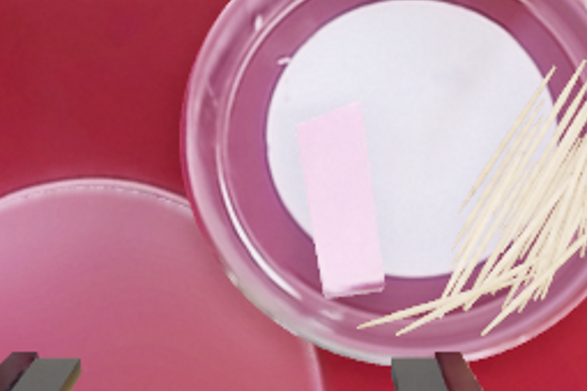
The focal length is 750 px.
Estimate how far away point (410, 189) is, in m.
0.243
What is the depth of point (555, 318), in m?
0.228
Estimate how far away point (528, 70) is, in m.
0.248
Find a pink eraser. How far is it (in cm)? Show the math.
Pixel: (337, 247)
Opposite edges: (327, 112), (353, 294)
Size in the image = sqrt((353 - 327)^2 + (294 - 112)^2) = 184 px
Actual size: about 5.9 cm
Depth = focal length * actual size / size in the image = 750 * 5.9 / 184 = 24.0 cm
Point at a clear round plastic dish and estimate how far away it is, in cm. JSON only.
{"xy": [380, 8], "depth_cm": 25.2}
